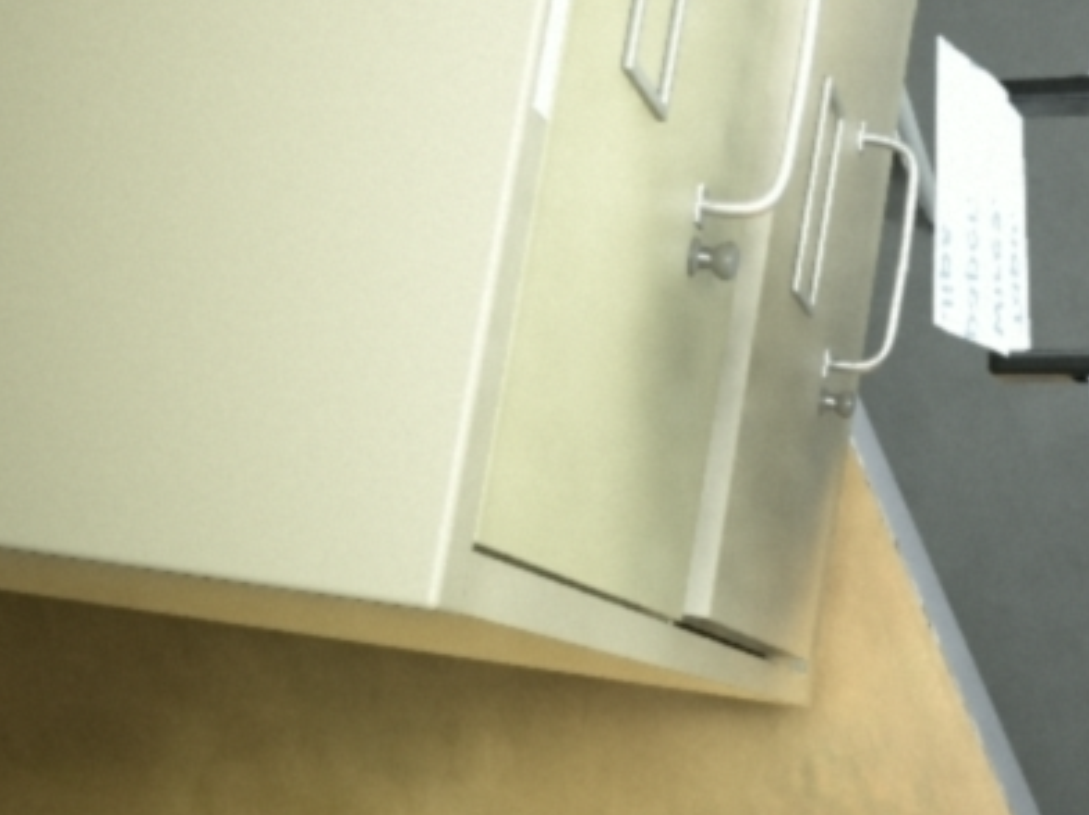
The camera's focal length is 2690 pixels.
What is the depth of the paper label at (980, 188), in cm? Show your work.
Real size ≈ 7.1 cm
Opposite edges: (980, 69), (980, 343)
Apparent size = 343 - 69 = 274 px
Depth = focal length * real size / apparent size = 2690 * 7.1 / 274 = 69.7 cm
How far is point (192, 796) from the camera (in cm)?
134.4
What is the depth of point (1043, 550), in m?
2.249
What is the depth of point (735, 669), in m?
1.059
